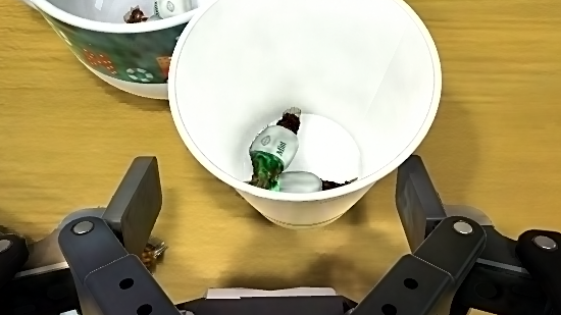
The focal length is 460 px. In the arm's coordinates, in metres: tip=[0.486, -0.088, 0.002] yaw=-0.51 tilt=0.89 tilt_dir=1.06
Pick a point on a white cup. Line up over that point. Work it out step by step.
White cup: pixel (358, 121)
Going straight down, the gripper lands at: (283, 189)
Offset right in the image: about 0.037 m
Offset up in the image: about 0.036 m
Image right, in the arm's axes = (cos(yaw), sin(yaw)) = (cos(-0.51), sin(-0.51)) = (0.873, -0.488)
Image up, in the arm's axes = (-sin(yaw), cos(yaw)) = (0.488, 0.873)
Move = offset right * image right + offset up * image up = 0.037 * (0.873, -0.488) + 0.036 * (0.488, 0.873) = (0.050, 0.013) m
Target = tip + move = (0.486, -0.088) + (0.050, 0.013) = (0.536, -0.075) m
Length of the move = sqrt(0.050^2 + 0.013^2) = 0.052 m
Already lined up (within 0.02 m)? 0.052 >= 0.02, so no
